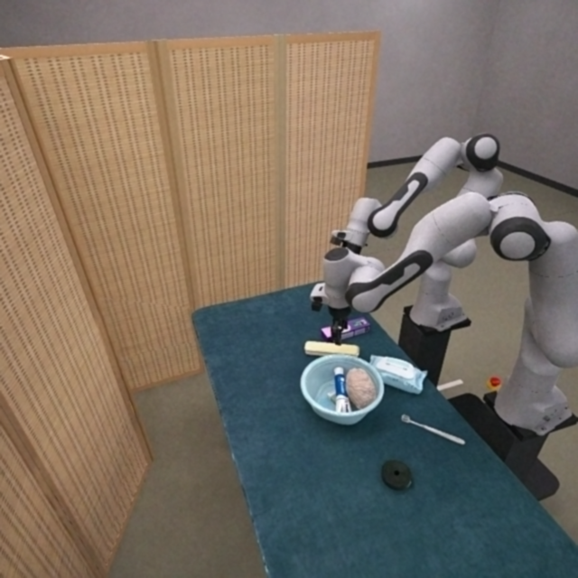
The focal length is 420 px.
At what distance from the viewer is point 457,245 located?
102.3cm

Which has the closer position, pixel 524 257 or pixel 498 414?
pixel 524 257

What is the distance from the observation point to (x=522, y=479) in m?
1.407

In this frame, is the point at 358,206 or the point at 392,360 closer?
the point at 392,360

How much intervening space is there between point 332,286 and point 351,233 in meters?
0.376

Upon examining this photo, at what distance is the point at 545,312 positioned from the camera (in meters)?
1.029

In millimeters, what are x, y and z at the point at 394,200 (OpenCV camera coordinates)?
(357, -298, 1412)

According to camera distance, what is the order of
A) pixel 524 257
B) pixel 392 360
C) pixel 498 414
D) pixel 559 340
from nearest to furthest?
pixel 524 257 → pixel 559 340 → pixel 498 414 → pixel 392 360

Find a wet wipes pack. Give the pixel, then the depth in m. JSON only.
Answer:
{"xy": [394, 374], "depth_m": 1.380}

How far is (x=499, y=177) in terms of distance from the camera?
1.407m

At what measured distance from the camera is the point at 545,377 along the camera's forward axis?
3.723 ft

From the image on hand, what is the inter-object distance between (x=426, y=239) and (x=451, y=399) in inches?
54.61

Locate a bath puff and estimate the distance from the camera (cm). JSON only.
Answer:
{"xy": [357, 393], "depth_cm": 125.0}

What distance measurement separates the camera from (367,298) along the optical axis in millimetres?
1101

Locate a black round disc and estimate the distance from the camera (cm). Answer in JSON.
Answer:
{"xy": [395, 478], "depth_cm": 111.0}

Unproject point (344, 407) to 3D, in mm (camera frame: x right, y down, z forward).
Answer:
(170, 363, 1272)

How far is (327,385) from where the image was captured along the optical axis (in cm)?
141.3

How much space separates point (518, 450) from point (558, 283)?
0.595 meters

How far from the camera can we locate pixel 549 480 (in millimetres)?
1753

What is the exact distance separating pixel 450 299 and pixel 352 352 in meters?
0.448
